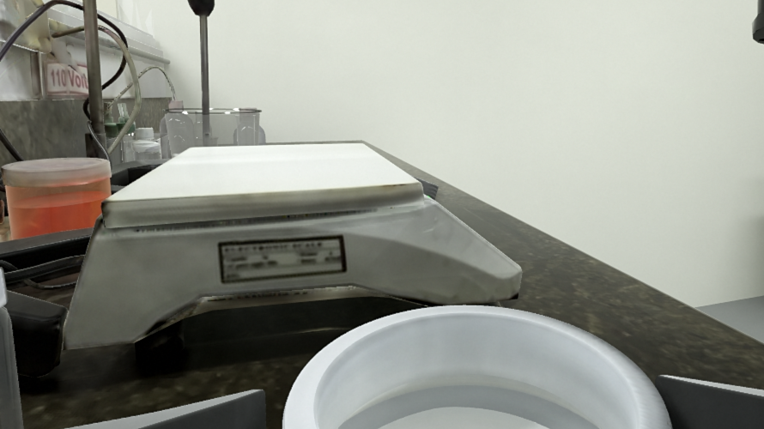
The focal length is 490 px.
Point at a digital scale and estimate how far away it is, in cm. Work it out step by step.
Location: (294, 263)
Endpoints: (73, 291), (519, 265)
Apparent span = sqrt((519 - 73)^2 + (291 - 265)^2) = 447 px
Actual span: about 27.1 cm
Distance = focal length * actual span / apparent span = 490 * 27.1 / 447 = 29.7 cm
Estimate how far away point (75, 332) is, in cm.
26.6
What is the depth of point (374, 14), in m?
1.819
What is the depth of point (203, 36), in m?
0.717
